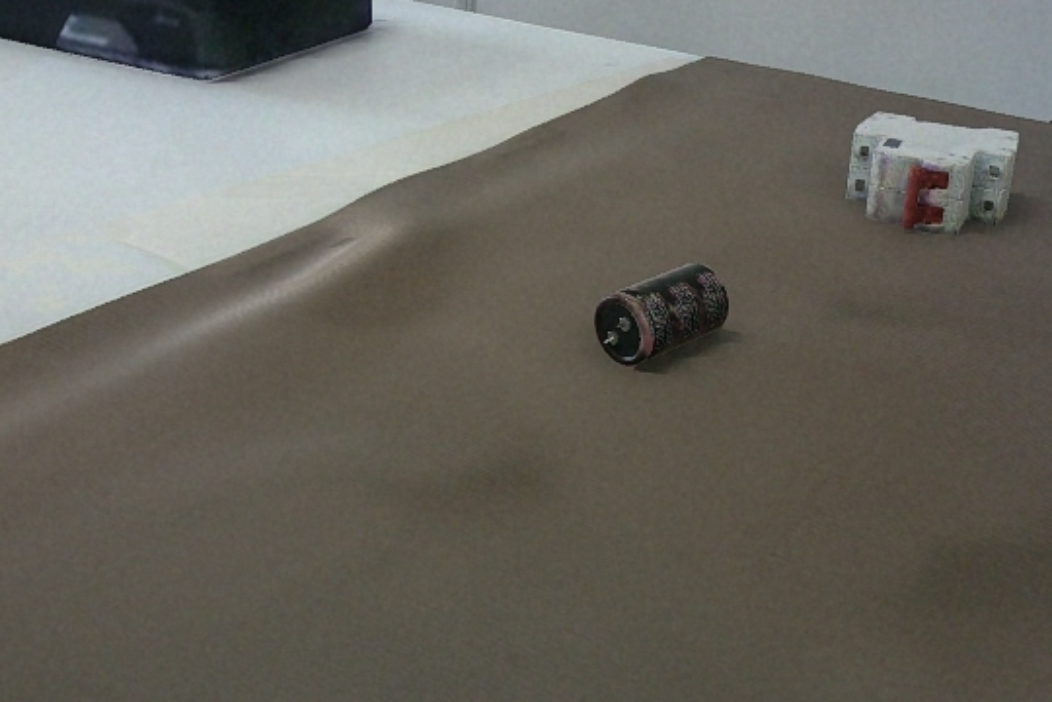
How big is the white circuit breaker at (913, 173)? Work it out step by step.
Real size ≈ 7.8 cm
Edge pixels: (849, 164), (1008, 187)
Apparent size = √((1008 − 849)² + (187 − 164)²) = 161 px
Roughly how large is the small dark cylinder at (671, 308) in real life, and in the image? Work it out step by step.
Real size ≈ 5.5 cm
Edge pixels: (598, 340), (724, 287)
Apparent size = √((724 − 598)² + (340 − 287)²) = 137 px
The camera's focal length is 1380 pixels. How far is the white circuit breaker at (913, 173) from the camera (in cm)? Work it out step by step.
Depth = focal length × real size ÷ apparent size = 1380 × 7.8 ÷ 161 = 66.9 cm
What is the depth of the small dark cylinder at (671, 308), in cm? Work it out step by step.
Depth = focal length × real size ÷ apparent size = 1380 × 5.5 ÷ 137 = 55.4 cm
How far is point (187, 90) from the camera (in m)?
0.877
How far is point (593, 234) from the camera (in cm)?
66.3
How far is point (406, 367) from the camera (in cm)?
53.9
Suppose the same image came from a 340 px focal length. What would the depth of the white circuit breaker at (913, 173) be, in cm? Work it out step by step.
Depth = focal length × real size ÷ apparent size = 340 × 7.8 ÷ 161 = 16.5 cm
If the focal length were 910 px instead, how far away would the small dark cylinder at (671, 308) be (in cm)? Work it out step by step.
Depth = focal length × real size ÷ apparent size = 910 × 5.5 ÷ 137 = 36.5 cm
